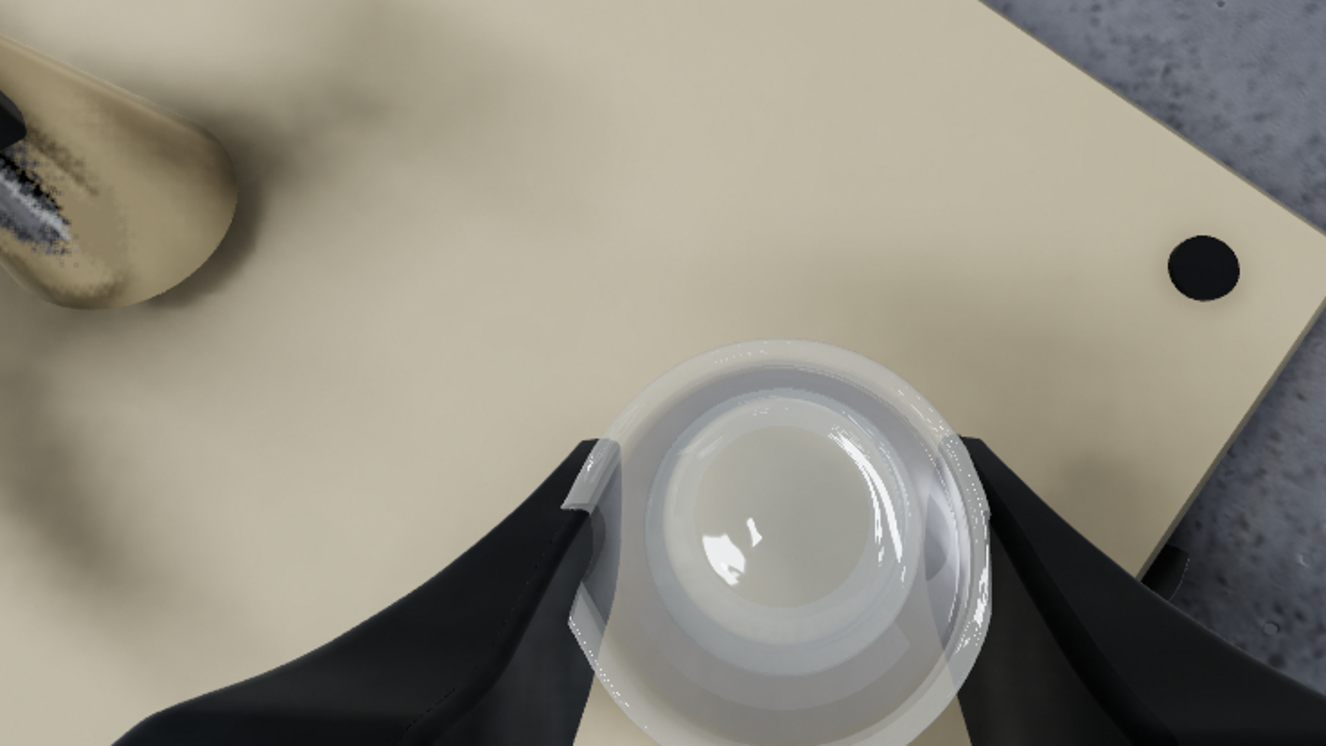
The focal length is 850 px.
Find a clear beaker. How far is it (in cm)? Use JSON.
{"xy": [836, 495], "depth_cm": 13.3}
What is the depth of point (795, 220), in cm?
18.7
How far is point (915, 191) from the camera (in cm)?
18.8
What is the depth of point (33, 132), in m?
0.142
